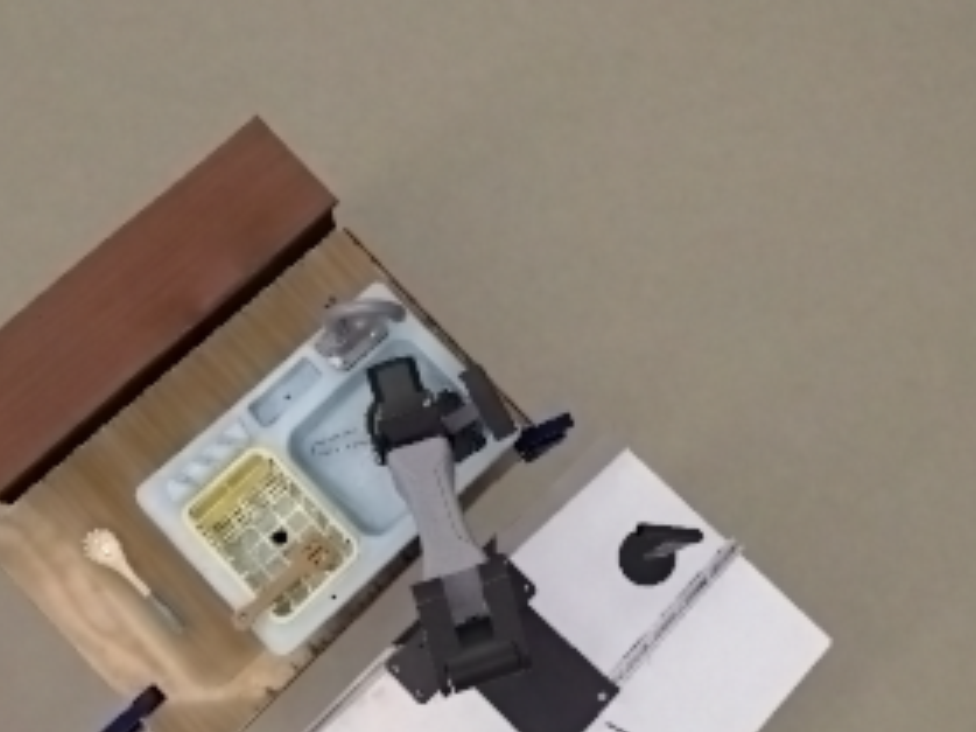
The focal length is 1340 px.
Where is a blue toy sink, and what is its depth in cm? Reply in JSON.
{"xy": [306, 383], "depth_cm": 168.2}
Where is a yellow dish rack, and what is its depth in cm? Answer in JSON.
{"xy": [211, 495], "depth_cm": 159.7}
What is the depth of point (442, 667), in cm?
126.0
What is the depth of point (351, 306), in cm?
148.4
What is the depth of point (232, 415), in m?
1.625
